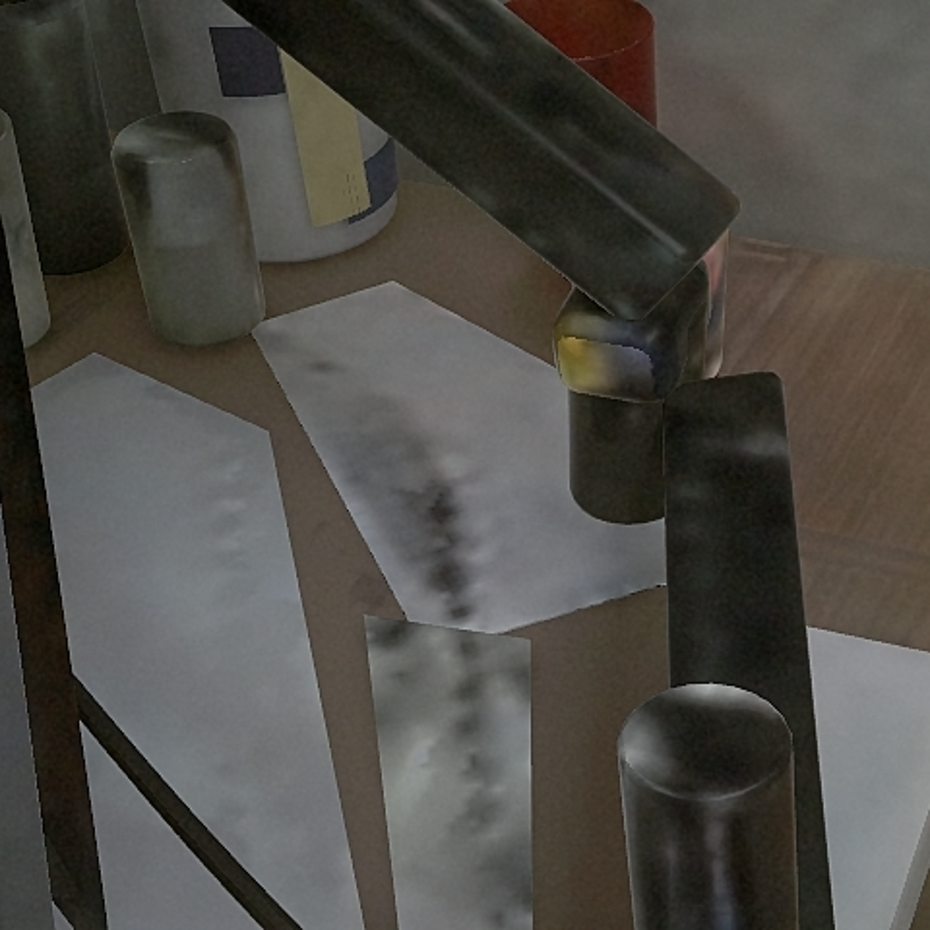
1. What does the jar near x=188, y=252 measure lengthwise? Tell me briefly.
It's 10.8 cm long.
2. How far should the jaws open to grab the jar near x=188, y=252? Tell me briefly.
Approximately 5.4 cm.
